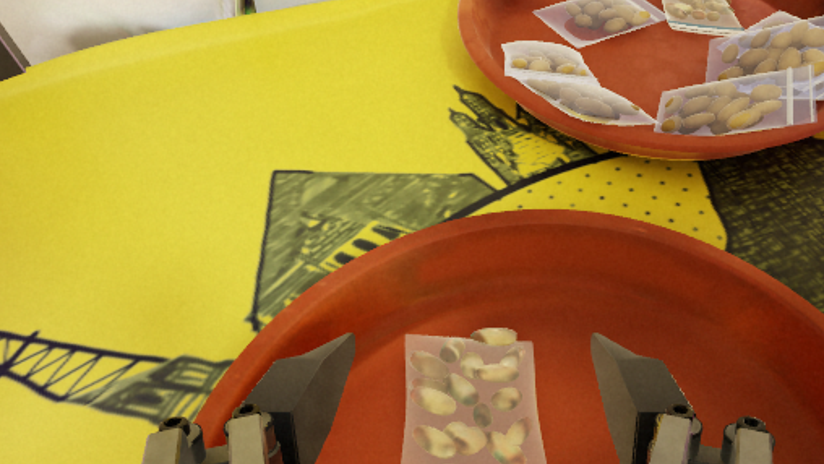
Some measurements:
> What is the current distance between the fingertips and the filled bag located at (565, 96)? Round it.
Around 0.15 m, I'd say.
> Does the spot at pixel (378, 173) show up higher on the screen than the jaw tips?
Yes.
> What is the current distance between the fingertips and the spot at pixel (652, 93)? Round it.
Around 0.23 m, I'd say.
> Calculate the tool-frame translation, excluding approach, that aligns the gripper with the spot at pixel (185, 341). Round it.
It's 0.12 m to the left and 0.03 m down.
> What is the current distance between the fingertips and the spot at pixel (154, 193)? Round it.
Around 0.21 m, I'd say.
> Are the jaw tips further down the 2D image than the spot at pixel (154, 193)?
Yes.
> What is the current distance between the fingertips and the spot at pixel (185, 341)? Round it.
Around 0.14 m, I'd say.
